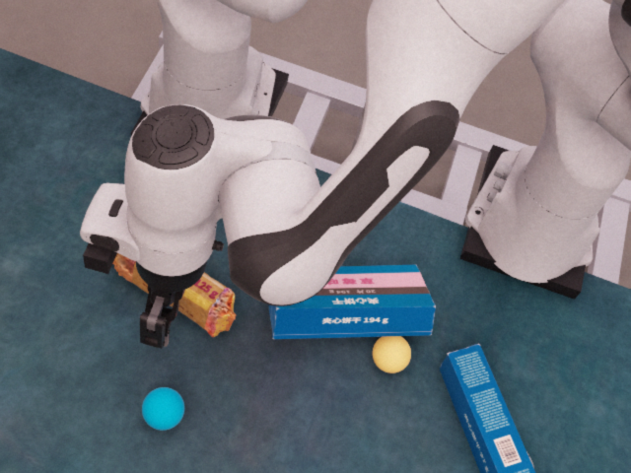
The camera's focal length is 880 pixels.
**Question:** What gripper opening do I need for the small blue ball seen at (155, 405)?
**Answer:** 1.9 in

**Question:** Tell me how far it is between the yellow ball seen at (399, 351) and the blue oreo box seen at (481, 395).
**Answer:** 4.5 in

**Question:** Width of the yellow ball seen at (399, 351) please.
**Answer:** 1.9 in

